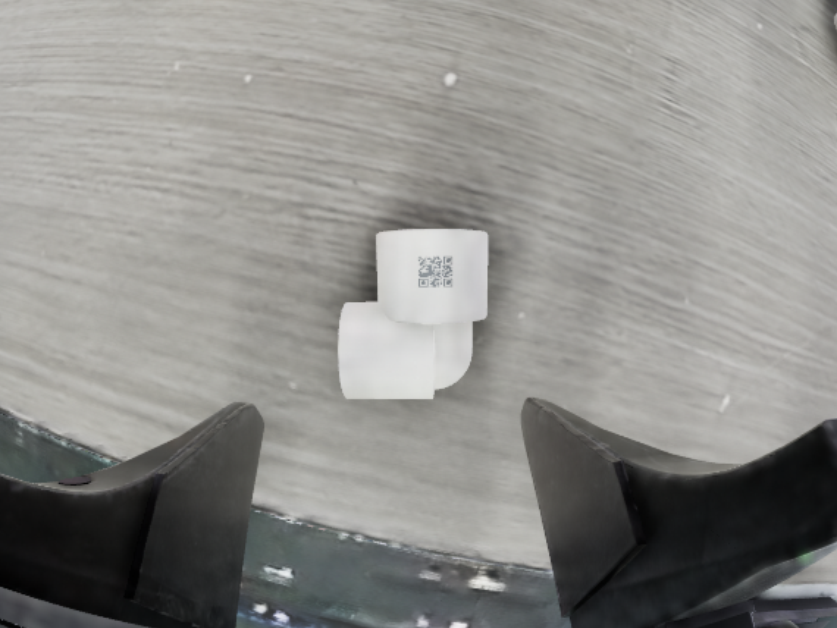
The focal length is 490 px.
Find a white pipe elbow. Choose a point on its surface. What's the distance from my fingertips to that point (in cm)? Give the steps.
Where the fingertips would meet: pixel (388, 394), depth ≈ 14.4 cm
White pipe elbow: pixel (372, 358), depth ≈ 15.3 cm
Forward = object depth - fingertip depth = 15.3 - 14.4 = 0.9 cm
Right of the fingertips ≈ -0.6 cm
Down from the fingertips ≈ -1.0 cm
Total distance = √(forward² + right² + down²) = √(0.9² + (-0.6)² + (-1.0)²) = 1.5 cm
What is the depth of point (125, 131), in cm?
17.1
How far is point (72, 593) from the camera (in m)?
0.054
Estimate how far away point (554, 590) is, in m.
0.203
